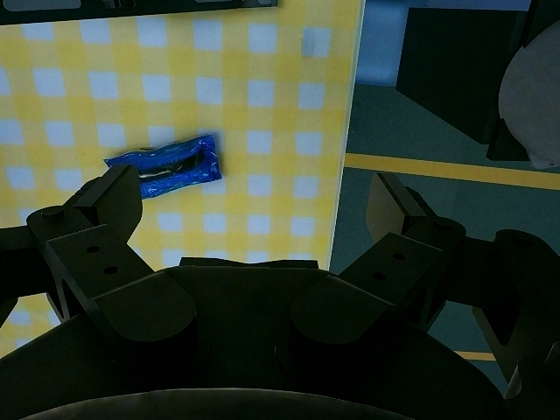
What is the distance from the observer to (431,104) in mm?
596

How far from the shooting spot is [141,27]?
388 mm

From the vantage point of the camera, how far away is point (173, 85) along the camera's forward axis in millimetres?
415

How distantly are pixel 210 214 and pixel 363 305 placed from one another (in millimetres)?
436

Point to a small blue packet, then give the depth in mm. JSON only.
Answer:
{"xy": [179, 172], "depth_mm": 422}

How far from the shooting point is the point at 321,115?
1.431 feet

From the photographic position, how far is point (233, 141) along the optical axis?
0.45m

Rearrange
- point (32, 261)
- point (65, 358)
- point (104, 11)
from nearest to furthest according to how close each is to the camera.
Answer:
1. point (65, 358)
2. point (32, 261)
3. point (104, 11)

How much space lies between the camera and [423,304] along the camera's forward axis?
8.7 cm

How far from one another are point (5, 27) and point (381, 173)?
1.380ft

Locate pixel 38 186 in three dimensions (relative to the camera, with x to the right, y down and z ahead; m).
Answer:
(-0.282, -0.027, 0.461)

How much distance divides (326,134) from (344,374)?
1.330ft

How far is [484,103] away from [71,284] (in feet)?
1.61

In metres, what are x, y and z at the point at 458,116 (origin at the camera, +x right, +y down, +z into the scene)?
(0.233, -0.121, 0.515)

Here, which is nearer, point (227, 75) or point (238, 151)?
point (227, 75)

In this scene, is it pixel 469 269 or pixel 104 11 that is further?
pixel 104 11

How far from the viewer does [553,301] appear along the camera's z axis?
7.9 cm

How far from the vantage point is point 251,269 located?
85 mm
